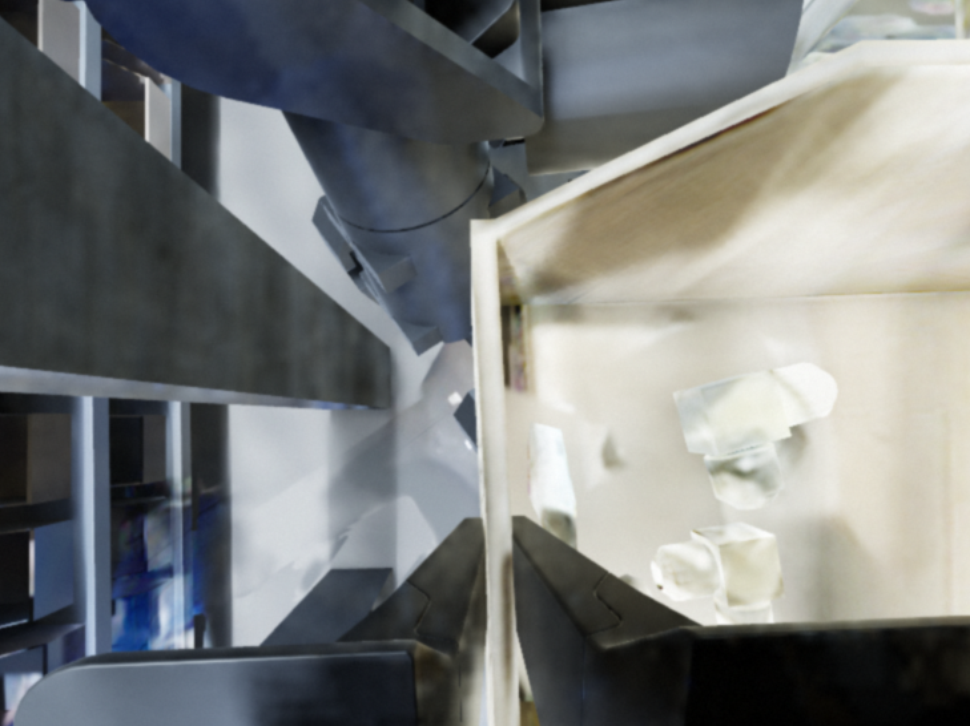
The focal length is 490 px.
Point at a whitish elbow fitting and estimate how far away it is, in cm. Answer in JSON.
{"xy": [732, 432], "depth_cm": 13.4}
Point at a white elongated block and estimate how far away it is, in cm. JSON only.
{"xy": [546, 497], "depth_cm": 14.7}
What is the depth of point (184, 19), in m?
0.071
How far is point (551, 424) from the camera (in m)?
0.152
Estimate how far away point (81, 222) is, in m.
0.235
